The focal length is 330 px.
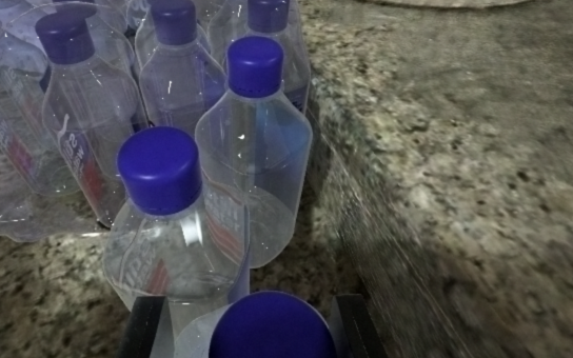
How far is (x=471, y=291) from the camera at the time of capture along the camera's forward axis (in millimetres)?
164

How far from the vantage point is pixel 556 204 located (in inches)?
7.89

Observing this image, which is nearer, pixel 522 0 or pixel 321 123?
pixel 321 123

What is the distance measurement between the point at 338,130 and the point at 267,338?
18.9cm

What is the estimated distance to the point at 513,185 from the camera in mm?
207

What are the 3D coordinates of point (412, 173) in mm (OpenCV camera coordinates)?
(71, -3, 206)

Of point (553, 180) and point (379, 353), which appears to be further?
point (553, 180)

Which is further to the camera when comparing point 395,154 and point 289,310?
point 395,154

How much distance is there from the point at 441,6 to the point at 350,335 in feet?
1.267

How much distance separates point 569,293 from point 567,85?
191mm

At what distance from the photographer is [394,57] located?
297 mm

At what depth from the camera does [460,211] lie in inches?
7.51

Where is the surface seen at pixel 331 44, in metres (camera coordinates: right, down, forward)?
(0.038, -0.121, 0.306)

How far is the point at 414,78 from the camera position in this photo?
10.89 inches

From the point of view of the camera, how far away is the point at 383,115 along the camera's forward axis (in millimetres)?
242

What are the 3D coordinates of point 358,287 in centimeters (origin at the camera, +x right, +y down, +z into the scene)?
(5.5, 8.8, 27.9)

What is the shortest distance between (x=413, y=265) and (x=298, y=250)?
0.116 metres

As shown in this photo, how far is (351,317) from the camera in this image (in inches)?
3.12

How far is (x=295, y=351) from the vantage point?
7.4 cm

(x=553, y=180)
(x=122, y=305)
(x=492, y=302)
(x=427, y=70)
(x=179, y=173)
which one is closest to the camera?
(x=179, y=173)

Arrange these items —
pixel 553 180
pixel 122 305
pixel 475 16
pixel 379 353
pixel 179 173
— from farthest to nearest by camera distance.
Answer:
pixel 475 16, pixel 122 305, pixel 553 180, pixel 179 173, pixel 379 353

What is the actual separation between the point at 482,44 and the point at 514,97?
0.081 meters

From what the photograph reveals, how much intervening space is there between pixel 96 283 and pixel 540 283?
0.933 feet
